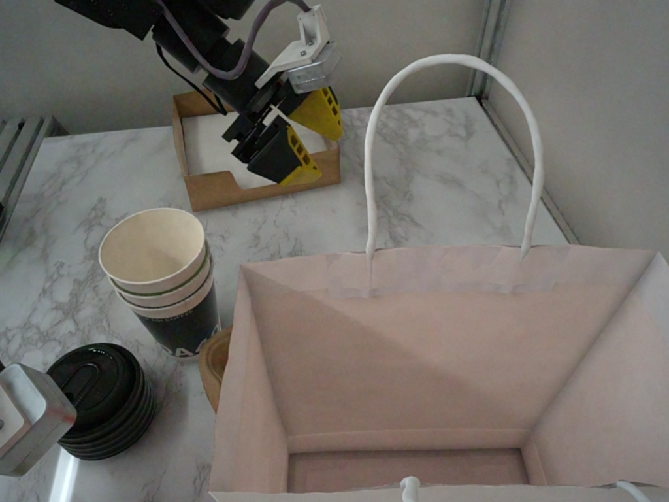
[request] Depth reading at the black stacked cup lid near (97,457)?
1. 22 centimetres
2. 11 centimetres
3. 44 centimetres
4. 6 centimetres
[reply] 3. 44 centimetres
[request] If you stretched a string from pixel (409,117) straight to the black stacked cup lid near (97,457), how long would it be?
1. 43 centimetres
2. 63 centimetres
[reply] 2. 63 centimetres
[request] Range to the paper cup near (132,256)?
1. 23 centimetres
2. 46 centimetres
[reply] 2. 46 centimetres
